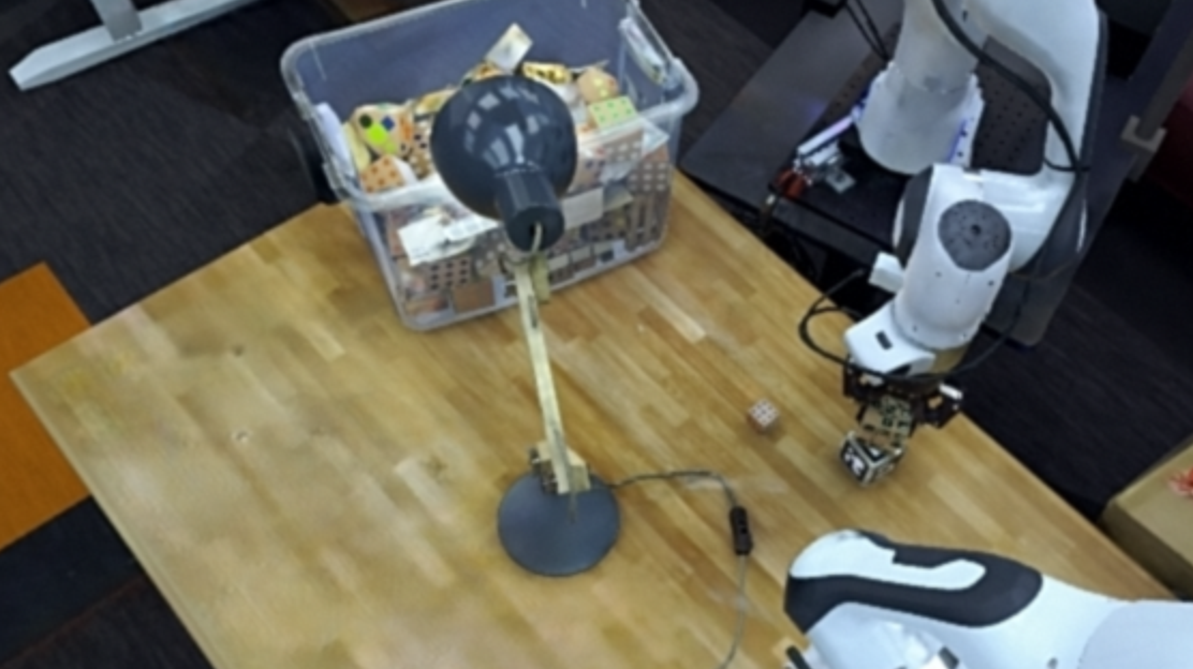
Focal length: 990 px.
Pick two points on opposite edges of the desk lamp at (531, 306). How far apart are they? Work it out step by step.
Real span ≈ 57.2 cm
Edge pixels: (490, 75), (580, 572)
Apparent span = √((580 - 490)² + (572 - 75)²) = 505 px
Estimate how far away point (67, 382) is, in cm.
127.2
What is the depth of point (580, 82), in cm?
130.9
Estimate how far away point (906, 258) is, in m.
0.984
